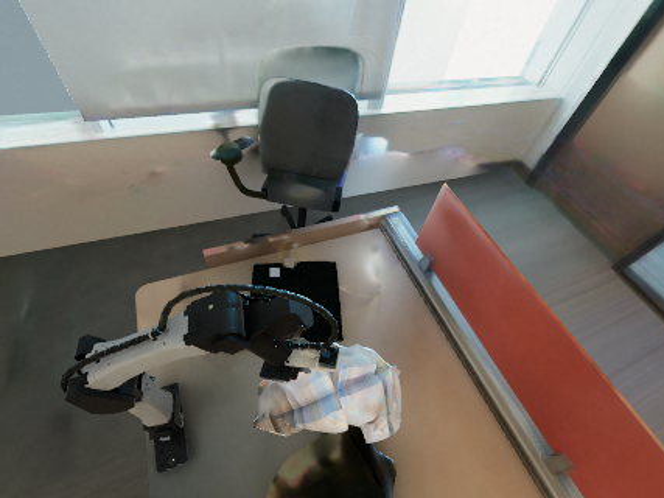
In three-dimensional space, how far apart are point (557, 386) and the office chair at (290, 153) (metres)?
1.334
Who is nearer to the camera, point (381, 434) or the office chair at (290, 153)?
point (381, 434)
Depth to point (0, 487), please. I need it in metres.
1.369
I'd like the distance from the camera to point (473, 274). I need it in metres.
0.991
